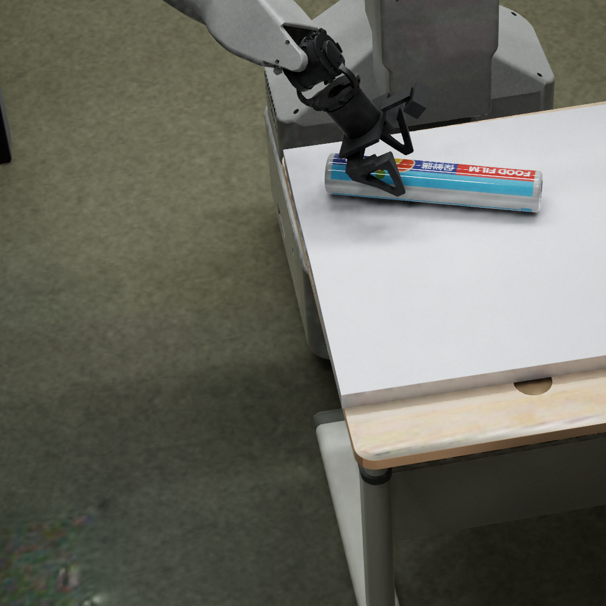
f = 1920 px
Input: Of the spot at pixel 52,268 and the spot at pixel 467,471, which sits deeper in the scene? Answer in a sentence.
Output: Between the spot at pixel 52,268 and the spot at pixel 467,471, the greater distance from the camera belongs to the spot at pixel 52,268.
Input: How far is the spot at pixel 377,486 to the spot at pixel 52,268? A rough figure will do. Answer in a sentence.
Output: Taking depth into account, the spot at pixel 377,486 and the spot at pixel 52,268 are 1.1 m apart.
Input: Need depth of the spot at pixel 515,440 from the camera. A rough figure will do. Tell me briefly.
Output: The spot at pixel 515,440 sits 2.4 m from the camera.
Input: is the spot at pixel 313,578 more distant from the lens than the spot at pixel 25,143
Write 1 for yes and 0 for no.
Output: 0
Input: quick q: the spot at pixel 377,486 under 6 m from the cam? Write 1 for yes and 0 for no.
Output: 1
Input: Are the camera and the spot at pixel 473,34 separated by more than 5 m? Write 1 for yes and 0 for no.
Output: 0
